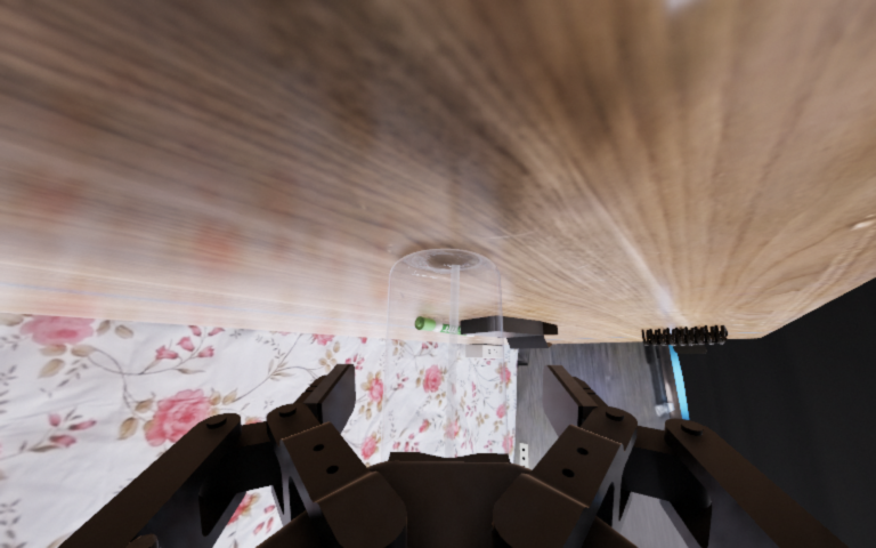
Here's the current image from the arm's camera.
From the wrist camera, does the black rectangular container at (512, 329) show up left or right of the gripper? right
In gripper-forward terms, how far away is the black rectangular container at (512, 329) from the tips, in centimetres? 24.3
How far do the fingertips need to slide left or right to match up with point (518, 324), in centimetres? right 9.1
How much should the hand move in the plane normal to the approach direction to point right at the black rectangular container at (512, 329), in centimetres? right 8.2 and down 4.8
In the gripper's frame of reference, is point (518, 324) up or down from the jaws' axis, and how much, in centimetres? down 4.5
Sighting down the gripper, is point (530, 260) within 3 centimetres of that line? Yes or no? No.
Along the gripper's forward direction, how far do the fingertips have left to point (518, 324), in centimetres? 25.3
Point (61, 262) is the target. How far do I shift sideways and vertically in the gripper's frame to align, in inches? left 8.7 and up 2.1
